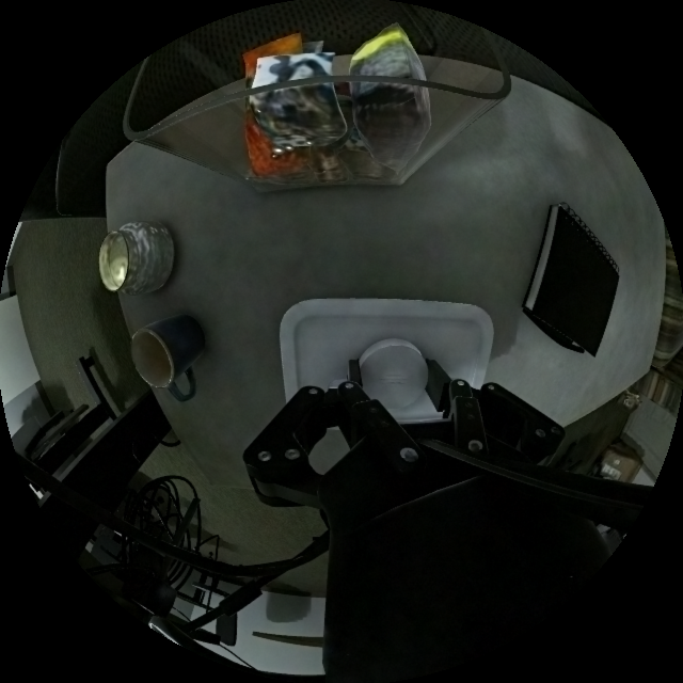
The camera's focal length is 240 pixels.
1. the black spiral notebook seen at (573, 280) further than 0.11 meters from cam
Yes
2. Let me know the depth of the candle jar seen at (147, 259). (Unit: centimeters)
Around 15.9 centimeters
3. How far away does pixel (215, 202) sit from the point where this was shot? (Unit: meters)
Around 0.182 meters
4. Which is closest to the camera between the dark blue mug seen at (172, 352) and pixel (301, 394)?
Pixel (301, 394)
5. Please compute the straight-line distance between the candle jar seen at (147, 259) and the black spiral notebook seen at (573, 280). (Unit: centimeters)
Around 44.6 centimeters
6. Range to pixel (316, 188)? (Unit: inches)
Around 7.1 inches
